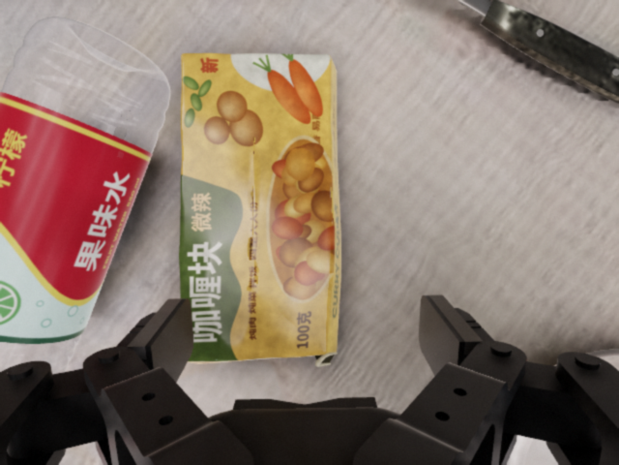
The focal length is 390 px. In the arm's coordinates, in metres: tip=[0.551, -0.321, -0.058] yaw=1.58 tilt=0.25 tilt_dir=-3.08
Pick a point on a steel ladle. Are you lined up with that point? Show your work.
Steel ladle: at (587, 70)
Spot straight below the gripper: (307, 299)
Error right in the image ≈ 0.141 m
Error up in the image ≈ 0.111 m
Image right, in the arm's axes = (cos(yaw), sin(yaw)) = (cos(1.58), sin(1.58)) = (-0.009, 1.000)
Image up, in the arm's axes = (-sin(yaw), cos(yaw)) = (-1.000, -0.009)
Move = error right × image right + error up × image up = 0.141 × (-0.009, 1.000) + 0.111 × (-1.000, -0.009) = (-0.112, 0.140) m
New position = tip + move = (0.551, -0.321) + (-0.112, 0.140) = (0.439, -0.181) m
Length of the move = √((-0.112)² + 0.140²) = 0.179 m
Lined up (within 0.02 m)? 0.179 ≥ 0.02, so no
